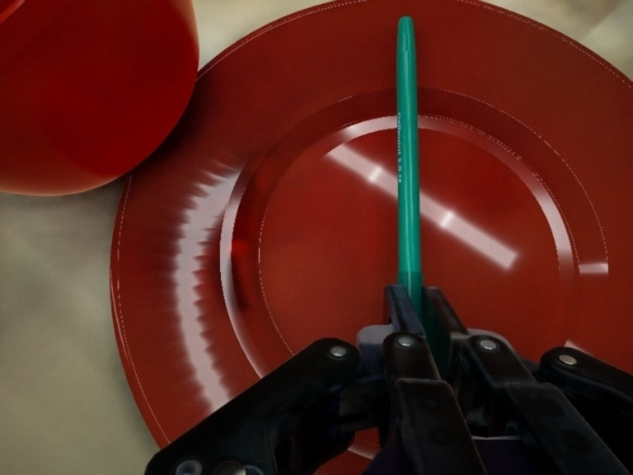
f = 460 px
1. Give the depth of the green pen seen at <410, 120> relative to the camera.
Approx. 18.0 centimeters.
2. From the camera, how far is the surface at <325, 383>?
Approx. 10.4 centimeters.
3. The surface at <125, 162> vs the surface at <407, 460>: how much deeper into the scene is the first?
Approx. 9.6 centimeters.
4. Can you tell how far the surface at <565, 71> is from the camera?
Approx. 22.4 centimeters.
5. How far from the surface at <325, 383> is the green pen seen at <410, 120>?
Approx. 11.5 centimeters.
6. distance from camera to the surface at <104, 423>?
Approx. 19.1 centimeters.
7. What's the depth to the surface at <191, 322>?
Approx. 18.5 centimeters.
8. Is the surface at <414, 106> less than 30 centimeters out from the lens? Yes or no?
Yes.
